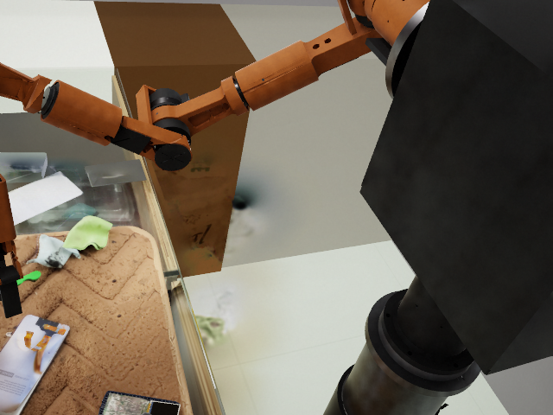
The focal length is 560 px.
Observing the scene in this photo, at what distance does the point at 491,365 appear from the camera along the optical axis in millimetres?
543

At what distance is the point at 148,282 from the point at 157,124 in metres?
0.302

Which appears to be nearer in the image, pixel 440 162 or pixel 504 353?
pixel 504 353

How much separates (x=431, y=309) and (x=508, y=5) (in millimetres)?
349

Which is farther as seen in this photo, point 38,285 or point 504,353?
point 38,285

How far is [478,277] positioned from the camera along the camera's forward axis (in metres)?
0.545

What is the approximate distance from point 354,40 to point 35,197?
2.283 ft

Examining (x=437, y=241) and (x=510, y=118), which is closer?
(x=510, y=118)

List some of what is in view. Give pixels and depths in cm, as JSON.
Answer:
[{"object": "translucent grey film", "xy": [113, 169], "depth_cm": 122.2}, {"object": "light green cloth", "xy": [85, 230], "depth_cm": 105.1}, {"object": "white paper sheet", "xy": [61, 187], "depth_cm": 115.2}, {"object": "dark blue phone chassis", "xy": [105, 399], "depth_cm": 83.3}, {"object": "light blue stained cloth", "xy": [55, 251], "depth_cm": 99.5}]

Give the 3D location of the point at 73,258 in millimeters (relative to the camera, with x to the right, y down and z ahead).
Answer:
(-365, 93, 1018)

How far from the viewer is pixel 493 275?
1.725ft

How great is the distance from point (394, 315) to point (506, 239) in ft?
0.946

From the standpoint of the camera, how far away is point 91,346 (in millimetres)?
897

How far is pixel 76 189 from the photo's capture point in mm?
1155

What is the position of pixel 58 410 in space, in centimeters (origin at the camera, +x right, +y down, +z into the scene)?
(-31.4, 29.2, 81.3)

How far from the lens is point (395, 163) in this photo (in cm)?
65.0

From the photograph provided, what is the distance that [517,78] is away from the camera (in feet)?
1.557

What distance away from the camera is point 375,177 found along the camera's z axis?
69.1 centimetres
